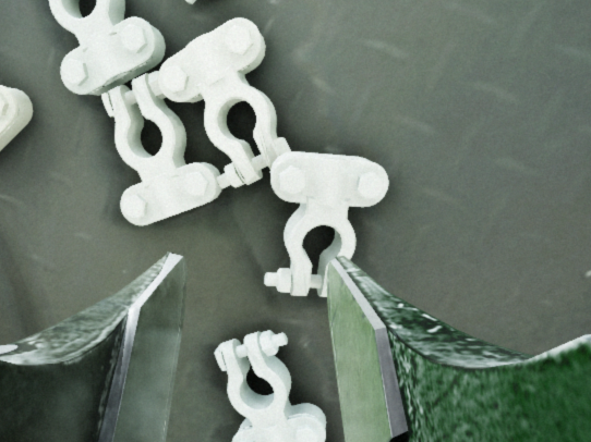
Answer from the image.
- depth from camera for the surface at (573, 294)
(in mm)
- About 208 millimetres
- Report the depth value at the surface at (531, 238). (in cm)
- About 20.7 centimetres
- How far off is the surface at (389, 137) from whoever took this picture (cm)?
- About 20.9 centimetres
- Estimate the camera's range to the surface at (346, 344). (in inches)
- About 4.8 inches
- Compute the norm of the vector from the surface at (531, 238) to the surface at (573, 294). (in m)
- About 0.029 metres
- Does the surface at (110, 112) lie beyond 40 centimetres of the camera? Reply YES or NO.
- NO
